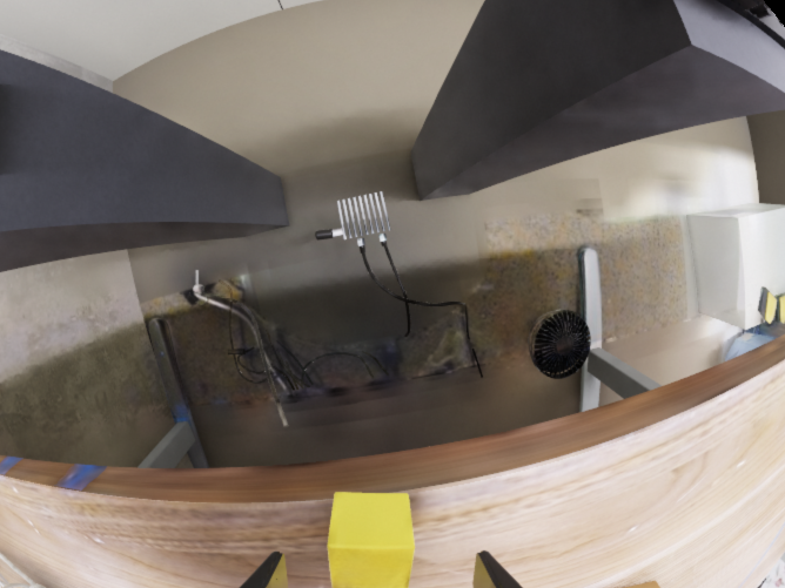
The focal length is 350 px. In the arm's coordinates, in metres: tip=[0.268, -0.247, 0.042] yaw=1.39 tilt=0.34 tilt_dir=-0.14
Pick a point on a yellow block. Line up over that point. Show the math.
Yellow block: pixel (377, 542)
Where the gripper would land: (380, 553)
Error right in the picture ≈ -0.001 m
Error up in the picture ≈ 0.003 m
Picture right, in the arm's axes = (cos(yaw), sin(yaw)) = (cos(1.39), sin(1.39)) = (0.180, 0.984)
Picture up, in the arm's axes = (-sin(yaw), cos(yaw)) = (-0.984, 0.180)
Move = error right × picture right + error up × picture up = -0.001 × (0.180, 0.984) + 0.003 × (-0.984, 0.180) = (-0.003, 0.000) m
Goal = tip + move = (0.268, -0.247) + (-0.003, 0.000) = (0.265, -0.247) m
Distance to move = √((-0.003)² + 0.000²) = 0.003 m
Lined up to begin with (within 0.02 m)? 0.003 < 0.02, so yes
